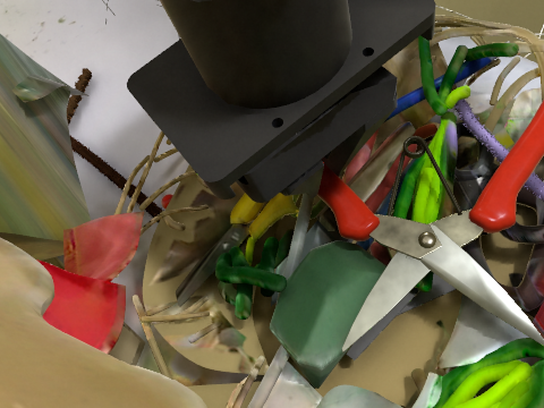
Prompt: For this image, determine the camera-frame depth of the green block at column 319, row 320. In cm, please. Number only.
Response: 22.0

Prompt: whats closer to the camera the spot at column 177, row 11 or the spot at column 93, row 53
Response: spot at column 177, row 11

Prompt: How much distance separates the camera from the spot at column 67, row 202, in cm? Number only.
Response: 22.4

